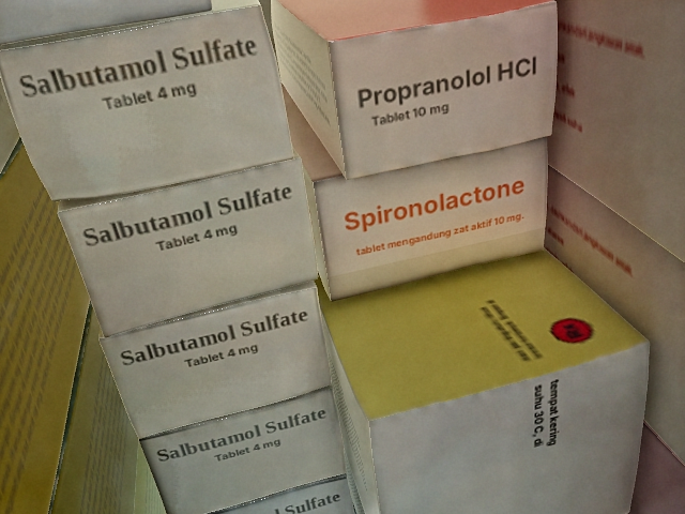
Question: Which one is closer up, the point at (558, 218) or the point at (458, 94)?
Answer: point at (458, 94)

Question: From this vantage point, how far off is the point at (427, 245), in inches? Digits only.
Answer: 7.3

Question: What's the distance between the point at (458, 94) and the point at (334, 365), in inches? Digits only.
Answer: 3.2

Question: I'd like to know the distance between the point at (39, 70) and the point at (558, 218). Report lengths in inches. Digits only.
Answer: 5.4

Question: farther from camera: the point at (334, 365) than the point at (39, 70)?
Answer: Yep

